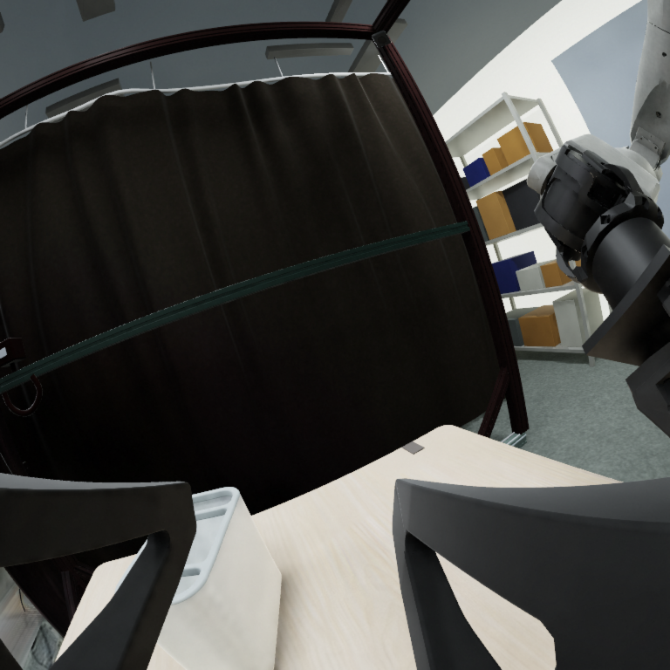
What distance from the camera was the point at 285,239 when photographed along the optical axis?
1413 mm

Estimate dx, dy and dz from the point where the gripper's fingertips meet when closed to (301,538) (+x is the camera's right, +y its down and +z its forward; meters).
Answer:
(-0.028, 0.191, 0.267)

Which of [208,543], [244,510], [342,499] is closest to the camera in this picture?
[244,510]

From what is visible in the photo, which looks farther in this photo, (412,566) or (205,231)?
(205,231)

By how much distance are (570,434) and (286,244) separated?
1.52 metres

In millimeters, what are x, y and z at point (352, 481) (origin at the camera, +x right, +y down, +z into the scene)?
(25, 201, 439)

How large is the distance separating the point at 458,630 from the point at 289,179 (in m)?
1.59

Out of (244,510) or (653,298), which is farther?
(244,510)

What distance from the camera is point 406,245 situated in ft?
3.71

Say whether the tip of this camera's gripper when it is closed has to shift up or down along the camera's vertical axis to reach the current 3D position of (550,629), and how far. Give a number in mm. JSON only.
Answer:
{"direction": "up", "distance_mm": 19}

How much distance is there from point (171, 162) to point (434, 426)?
5.725 ft

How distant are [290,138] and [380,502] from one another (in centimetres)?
161.9

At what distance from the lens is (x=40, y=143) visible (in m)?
0.90

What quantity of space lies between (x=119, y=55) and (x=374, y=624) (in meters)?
1.64

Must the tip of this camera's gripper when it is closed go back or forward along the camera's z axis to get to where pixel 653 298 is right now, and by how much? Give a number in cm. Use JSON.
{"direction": "forward", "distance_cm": 2.8}

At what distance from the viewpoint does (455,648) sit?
0.04 m

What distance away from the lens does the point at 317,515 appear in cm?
38.0

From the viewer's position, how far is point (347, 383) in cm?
151.6

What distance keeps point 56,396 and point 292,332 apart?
1025 millimetres

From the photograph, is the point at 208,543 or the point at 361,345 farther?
the point at 361,345

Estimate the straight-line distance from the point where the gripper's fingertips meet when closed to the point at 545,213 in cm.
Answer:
24.4

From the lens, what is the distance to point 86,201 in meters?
1.00

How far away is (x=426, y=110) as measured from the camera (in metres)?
1.19

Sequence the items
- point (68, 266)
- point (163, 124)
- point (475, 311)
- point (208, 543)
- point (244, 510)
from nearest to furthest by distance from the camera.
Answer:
point (244, 510)
point (208, 543)
point (68, 266)
point (163, 124)
point (475, 311)

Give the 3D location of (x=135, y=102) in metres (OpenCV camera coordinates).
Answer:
(-0.889, -1.036, 1.082)

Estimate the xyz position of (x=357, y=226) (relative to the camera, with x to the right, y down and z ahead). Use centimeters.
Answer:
(10.4, -50.6, 152.8)

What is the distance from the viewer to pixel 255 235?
1395 millimetres
